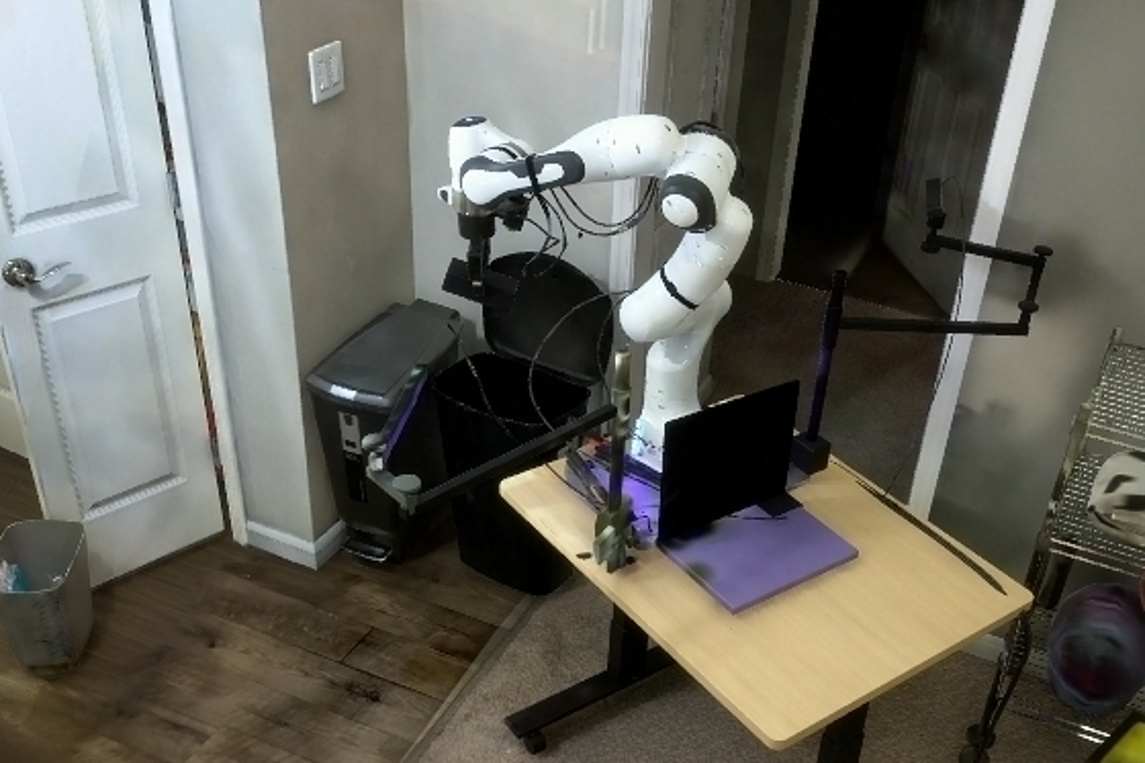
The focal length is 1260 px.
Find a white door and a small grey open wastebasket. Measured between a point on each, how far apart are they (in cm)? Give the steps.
White door: pixel (82, 127), depth ≈ 277.7 cm
Small grey open wastebasket: pixel (52, 614), depth ≈ 297.1 cm
Difference across the image ≈ 110.8 cm
Depth difference = 297.1 - 277.7 = 19.4 cm
Total distance = sqrt(difference across the image^2 + depth difference^2) = sqrt(110.8^2 + 19.4^2) = 112.5 cm
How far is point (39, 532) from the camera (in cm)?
314.0
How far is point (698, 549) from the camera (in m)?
2.478
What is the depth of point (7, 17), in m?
2.565
